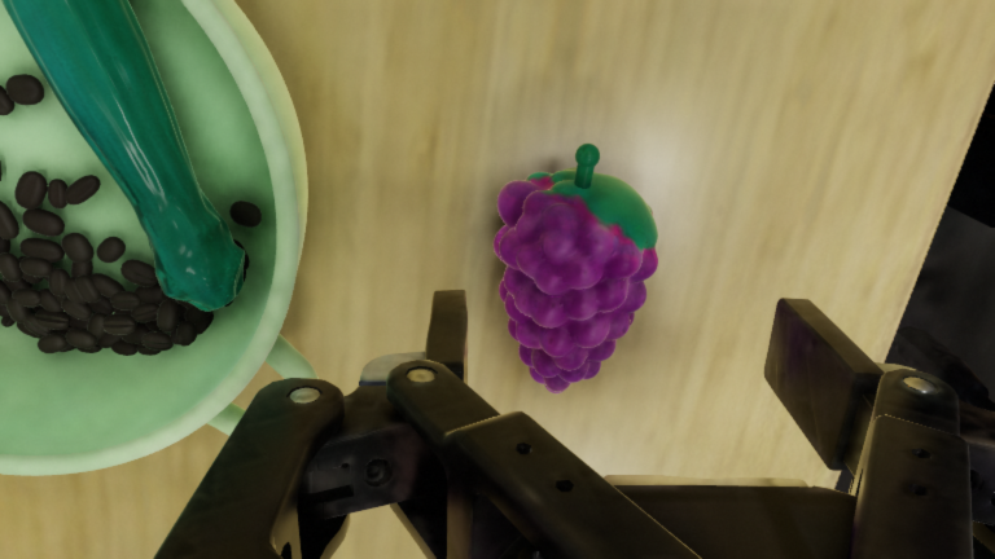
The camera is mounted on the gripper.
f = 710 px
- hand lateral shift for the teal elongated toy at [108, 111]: Left: 5.0 inches.
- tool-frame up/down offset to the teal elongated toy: Up: 1.8 inches.
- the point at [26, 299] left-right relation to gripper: Left.
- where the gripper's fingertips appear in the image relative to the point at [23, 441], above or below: Above.
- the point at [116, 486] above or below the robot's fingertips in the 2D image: Below.
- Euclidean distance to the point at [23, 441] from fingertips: 6.6 inches.
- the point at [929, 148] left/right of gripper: Right.
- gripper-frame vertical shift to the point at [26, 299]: Down: 0.7 inches.
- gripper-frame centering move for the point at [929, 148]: Right: 4.3 inches, then up: 1.1 inches.
